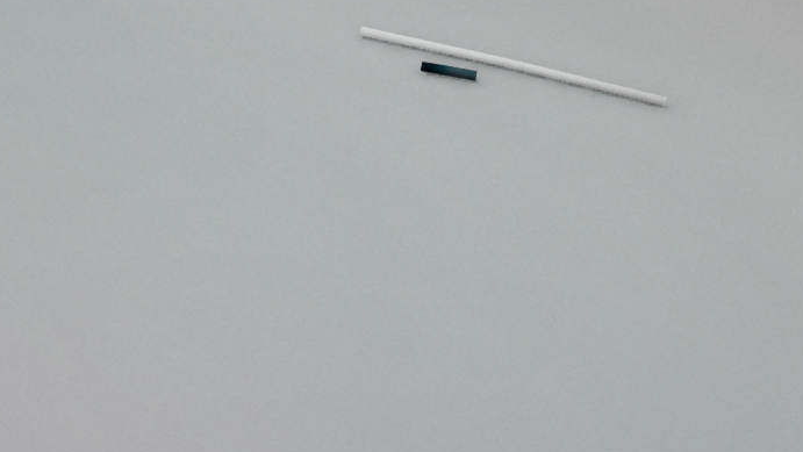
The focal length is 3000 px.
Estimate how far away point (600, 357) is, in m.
1.758
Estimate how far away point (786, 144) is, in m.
2.003
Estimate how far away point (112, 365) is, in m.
1.704
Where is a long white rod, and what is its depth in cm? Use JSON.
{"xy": [611, 86], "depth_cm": 204.0}
